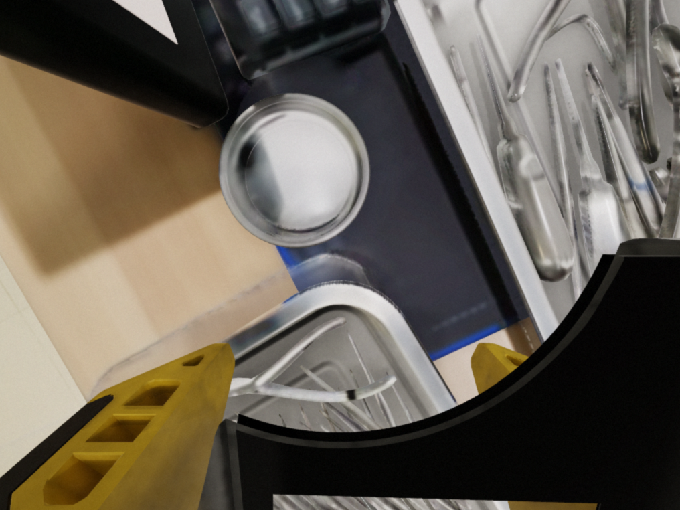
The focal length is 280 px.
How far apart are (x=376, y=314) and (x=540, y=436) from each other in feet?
0.45

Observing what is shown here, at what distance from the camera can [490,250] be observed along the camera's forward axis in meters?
0.18

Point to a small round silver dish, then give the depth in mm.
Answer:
(308,158), 168 mm

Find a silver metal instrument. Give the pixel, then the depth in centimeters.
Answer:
(243, 386), 17.3 centimeters

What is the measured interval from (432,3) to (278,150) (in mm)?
123

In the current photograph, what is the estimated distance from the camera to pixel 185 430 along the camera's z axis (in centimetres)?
7.9

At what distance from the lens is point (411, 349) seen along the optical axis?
150 millimetres

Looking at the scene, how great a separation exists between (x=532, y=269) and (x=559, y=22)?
0.15 metres

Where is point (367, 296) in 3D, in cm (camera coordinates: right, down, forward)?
(1.5, 2.2, 14.8)

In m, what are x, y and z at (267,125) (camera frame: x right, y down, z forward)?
(-0.042, -0.075, 0.162)

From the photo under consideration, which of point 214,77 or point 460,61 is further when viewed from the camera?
point 460,61

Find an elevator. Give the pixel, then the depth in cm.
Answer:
(513,151), 15.5 cm

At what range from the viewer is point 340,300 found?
5.82 inches

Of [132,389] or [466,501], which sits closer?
[132,389]

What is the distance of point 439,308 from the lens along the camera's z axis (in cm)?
17.9

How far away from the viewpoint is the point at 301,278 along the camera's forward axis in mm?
176

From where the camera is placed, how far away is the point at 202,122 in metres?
0.09

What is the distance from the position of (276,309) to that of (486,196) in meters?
0.13

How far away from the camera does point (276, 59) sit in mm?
148

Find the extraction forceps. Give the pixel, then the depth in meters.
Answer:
(636,71), 0.150 meters

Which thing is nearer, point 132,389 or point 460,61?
point 132,389
